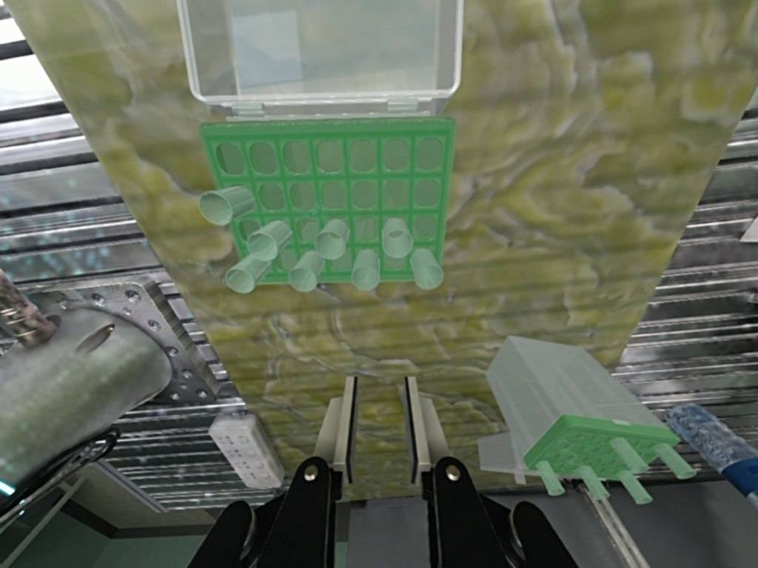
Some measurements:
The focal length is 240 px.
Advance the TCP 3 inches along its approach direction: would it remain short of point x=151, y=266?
Yes
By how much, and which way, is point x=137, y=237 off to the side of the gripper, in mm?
Left: 288 millimeters
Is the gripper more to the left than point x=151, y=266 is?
No
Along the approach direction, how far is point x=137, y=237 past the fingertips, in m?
0.203 meters
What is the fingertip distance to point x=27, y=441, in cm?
35.0 centimeters
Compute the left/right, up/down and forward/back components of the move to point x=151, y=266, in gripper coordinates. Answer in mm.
Left: 289 millimeters, then down: 29 millimeters, then forward: 203 millimeters
